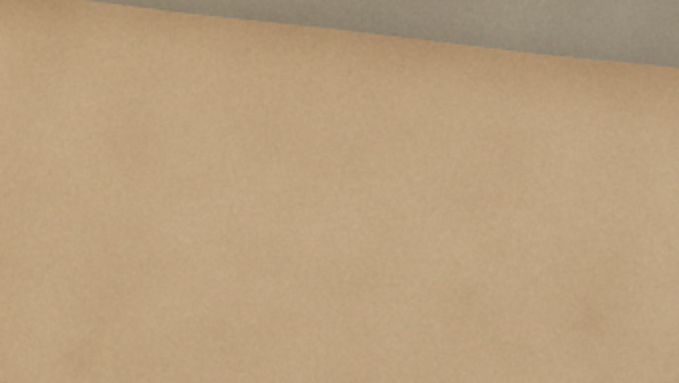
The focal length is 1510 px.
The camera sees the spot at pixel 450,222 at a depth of nine centimetres.
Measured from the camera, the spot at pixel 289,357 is nine centimetres away.
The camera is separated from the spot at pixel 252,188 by nine centimetres.
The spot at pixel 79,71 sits nine centimetres from the camera.
